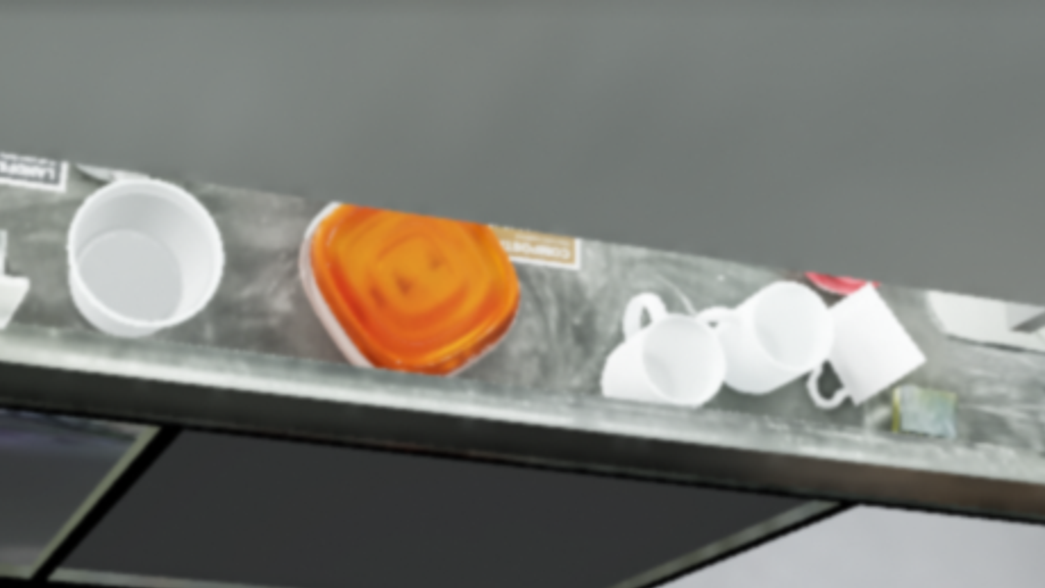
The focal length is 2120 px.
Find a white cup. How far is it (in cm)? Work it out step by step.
Position in the image: (864, 371)
Opposite edges: (809, 380), (896, 321)
Apparent size = √((896 − 809)² + (380 − 321)²) = 105 px
Physical size ≈ 9.1 cm
Distance = focal length × physical size / apparent size = 2120 × 9.1 / 105 = 183.7 cm
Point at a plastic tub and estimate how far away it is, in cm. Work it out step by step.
Position in the image: (146, 241)
Opposite edges: (145, 179), (145, 335)
Apparent size = 335 − 179 = 156 px
Physical size ≈ 11.9 cm
Distance = focal length × physical size / apparent size = 2120 × 11.9 / 156 = 161.7 cm
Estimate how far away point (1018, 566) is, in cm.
279.7
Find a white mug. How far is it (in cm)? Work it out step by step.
Position in the image: (778, 316)
Opposite edges: (754, 296), (791, 381)
Apparent size = √((791 − 754)² + (381 − 296)²) = 93 px
Physical size ≈ 7.9 cm
Distance = focal length × physical size / apparent size = 2120 × 7.9 / 93 = 180.1 cm
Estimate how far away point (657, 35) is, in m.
0.976
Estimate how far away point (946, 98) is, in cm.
103.9
